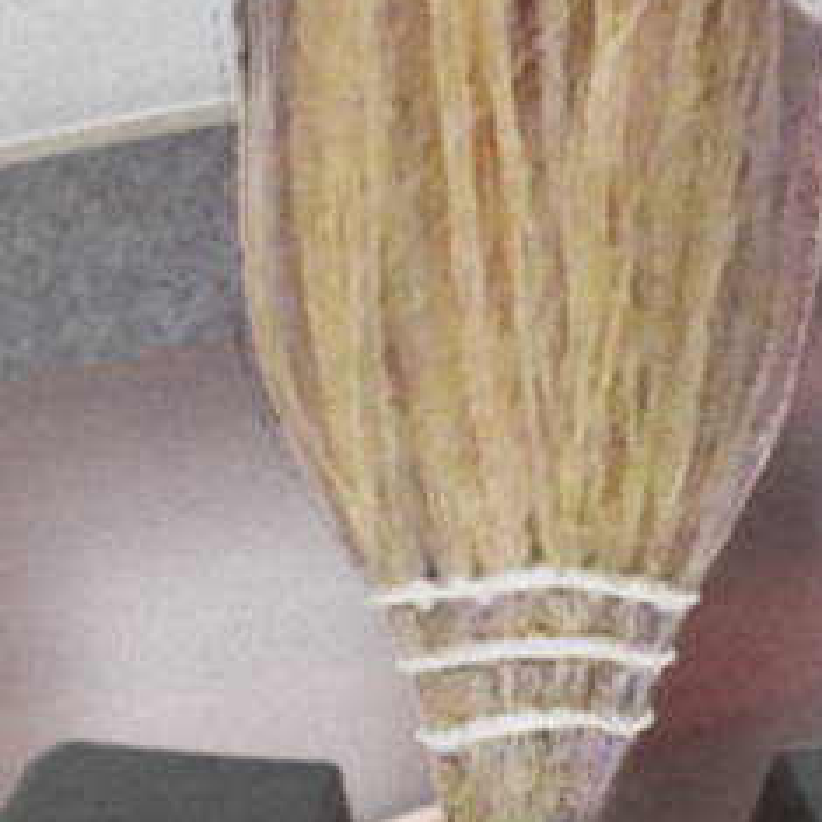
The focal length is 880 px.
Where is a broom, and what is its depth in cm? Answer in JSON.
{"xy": [554, 278], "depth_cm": 16.4}
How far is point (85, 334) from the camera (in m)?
1.28
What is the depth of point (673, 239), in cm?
16.8
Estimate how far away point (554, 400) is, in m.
0.16
